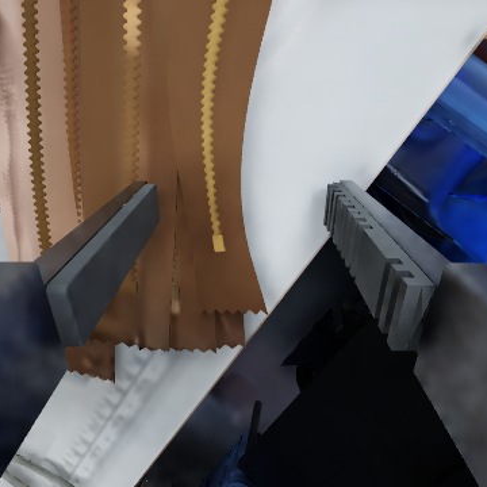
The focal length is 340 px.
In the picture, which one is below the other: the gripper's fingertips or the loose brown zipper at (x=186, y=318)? The loose brown zipper at (x=186, y=318).
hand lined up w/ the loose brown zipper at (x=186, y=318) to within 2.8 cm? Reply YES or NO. NO.
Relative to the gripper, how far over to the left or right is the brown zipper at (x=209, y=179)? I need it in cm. left 1.1
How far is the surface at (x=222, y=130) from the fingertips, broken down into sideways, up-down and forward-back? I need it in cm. left 0.6, up 1.8, forward 1.4
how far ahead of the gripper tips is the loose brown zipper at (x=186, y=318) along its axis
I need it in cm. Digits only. 0.6
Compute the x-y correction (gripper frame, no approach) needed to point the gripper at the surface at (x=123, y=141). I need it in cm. left 3.8, up 1.5
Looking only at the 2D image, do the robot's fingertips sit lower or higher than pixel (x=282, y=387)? Higher.
